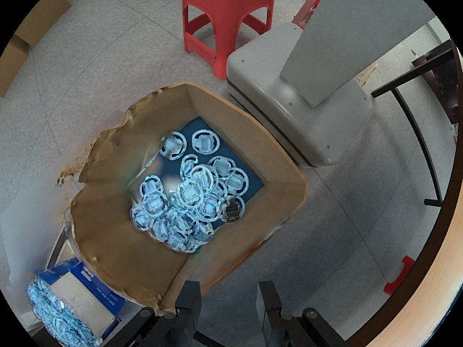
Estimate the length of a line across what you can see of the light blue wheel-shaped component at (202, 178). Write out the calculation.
Physical size ≈ 10.2 cm
Edge pixels: (193, 167), (211, 189)
Apparent size = √((211 − 193)² + (189 − 167)²) = 28 px
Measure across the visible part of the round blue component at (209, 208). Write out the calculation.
Physical size ≈ 10.5 cm
Edge pixels: (202, 219), (219, 196)
Apparent size = √((219 − 202)² + (219 − 196)²) = 29 px
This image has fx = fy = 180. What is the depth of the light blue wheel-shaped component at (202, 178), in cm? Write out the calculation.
Depth = focal length × physical size ÷ apparent size = 180 × 10.2 ÷ 28 = 65.6 cm
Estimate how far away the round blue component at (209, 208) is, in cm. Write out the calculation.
Depth = focal length × physical size ÷ apparent size = 180 × 10.5 ÷ 29 = 65.2 cm
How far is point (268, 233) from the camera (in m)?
0.375
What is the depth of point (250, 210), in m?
0.614
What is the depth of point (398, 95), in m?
0.637
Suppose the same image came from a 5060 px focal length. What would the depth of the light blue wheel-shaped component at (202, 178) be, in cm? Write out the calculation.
Depth = focal length × physical size ÷ apparent size = 5060 × 10.2 ÷ 28 = 1843.3 cm
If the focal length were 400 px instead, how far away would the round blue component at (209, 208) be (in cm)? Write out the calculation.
Depth = focal length × physical size ÷ apparent size = 400 × 10.5 ÷ 29 = 144.8 cm
